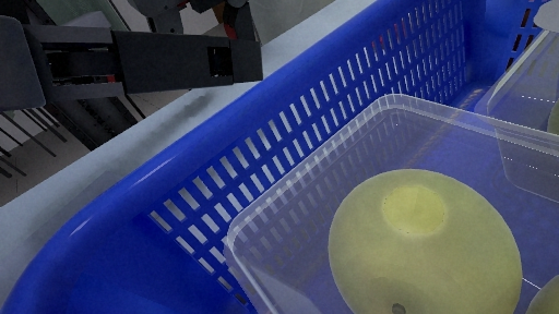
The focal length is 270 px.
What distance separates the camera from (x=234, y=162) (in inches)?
4.96

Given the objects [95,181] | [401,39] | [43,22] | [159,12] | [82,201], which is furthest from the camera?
[43,22]

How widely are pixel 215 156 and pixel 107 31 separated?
0.388 feet

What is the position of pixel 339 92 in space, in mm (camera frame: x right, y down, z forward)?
(34, -37, 152)

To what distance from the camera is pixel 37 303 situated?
81 mm

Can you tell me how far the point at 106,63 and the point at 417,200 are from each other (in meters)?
0.193

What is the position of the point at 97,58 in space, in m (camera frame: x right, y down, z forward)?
(-0.114, -0.062, 0.167)

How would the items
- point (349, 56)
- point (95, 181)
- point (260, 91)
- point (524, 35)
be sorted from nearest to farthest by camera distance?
point (260, 91)
point (349, 56)
point (524, 35)
point (95, 181)

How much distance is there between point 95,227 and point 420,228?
11.7 cm

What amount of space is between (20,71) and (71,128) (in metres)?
0.641

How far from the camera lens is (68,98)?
0.160 meters

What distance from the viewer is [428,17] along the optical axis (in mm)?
180

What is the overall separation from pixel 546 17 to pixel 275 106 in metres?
0.149

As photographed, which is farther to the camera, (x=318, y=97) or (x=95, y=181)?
(x=95, y=181)

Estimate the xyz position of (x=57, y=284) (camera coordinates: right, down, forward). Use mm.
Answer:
(-73, 42, 88)

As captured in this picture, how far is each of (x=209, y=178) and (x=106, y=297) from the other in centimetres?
5.8

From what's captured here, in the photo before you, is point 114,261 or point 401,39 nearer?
point 114,261

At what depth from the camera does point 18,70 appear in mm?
135

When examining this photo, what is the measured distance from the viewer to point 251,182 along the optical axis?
0.134m

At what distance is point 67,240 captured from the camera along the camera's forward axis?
9.5cm

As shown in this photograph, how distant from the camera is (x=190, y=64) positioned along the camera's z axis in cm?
20.9

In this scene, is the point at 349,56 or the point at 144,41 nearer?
the point at 349,56

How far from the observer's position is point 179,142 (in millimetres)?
117
